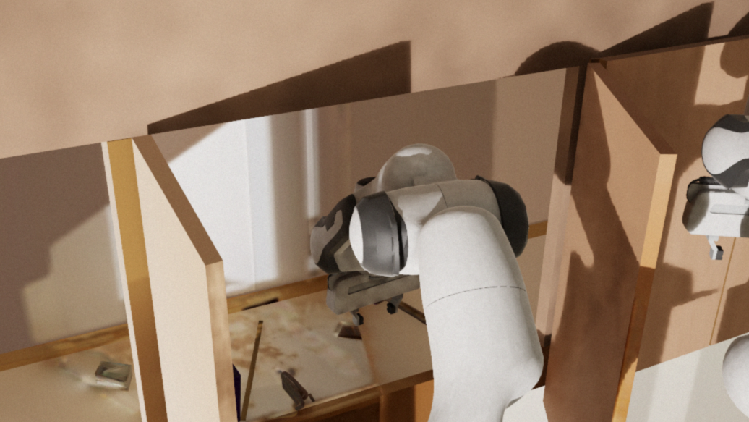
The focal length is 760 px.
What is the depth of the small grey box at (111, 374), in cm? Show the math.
Actual span ≈ 6.8 cm
Edge pixels: (96, 371), (131, 379)
Span in the image = √((131 - 96)² + (379 - 371)²) = 36 px
Distance = focal length · actual span / span in the image = 760 · 6.8 / 36 = 143.6 cm
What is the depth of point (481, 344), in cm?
73.8
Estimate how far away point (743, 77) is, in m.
1.357
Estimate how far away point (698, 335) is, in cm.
160.5
